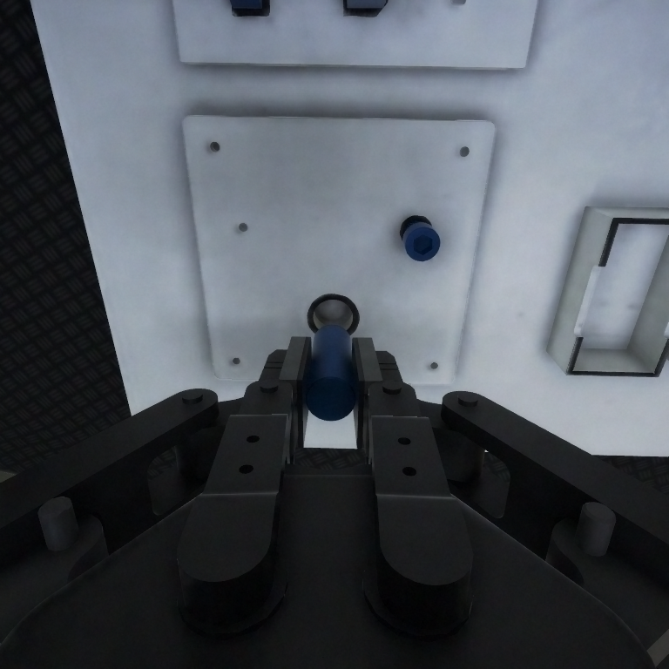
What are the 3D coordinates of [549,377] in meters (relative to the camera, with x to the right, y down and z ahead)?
(0.103, 0.021, 0.211)

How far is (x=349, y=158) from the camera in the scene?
0.159 meters

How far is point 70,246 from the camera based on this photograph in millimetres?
193

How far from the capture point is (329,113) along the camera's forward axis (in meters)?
0.161

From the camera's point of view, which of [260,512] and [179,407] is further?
[179,407]

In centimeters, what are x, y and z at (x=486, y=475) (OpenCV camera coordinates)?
(3.9, 3.6, 11.2)

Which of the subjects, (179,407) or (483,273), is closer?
(179,407)

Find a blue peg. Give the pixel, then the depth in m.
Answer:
(327, 403), 0.136 m

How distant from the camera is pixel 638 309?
7.64 inches

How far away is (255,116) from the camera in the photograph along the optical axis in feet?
0.519

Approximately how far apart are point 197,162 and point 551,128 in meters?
0.131

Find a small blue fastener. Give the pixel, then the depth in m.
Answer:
[428,239], 0.158 m

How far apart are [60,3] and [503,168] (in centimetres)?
16.5

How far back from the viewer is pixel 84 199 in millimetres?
177

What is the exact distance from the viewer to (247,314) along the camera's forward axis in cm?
18.9

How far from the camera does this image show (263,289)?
184mm

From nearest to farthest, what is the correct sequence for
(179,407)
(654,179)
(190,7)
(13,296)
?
1. (179,407)
2. (190,7)
3. (654,179)
4. (13,296)

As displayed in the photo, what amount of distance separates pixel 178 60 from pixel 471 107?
10.6 centimetres

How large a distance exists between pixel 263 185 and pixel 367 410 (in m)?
0.097
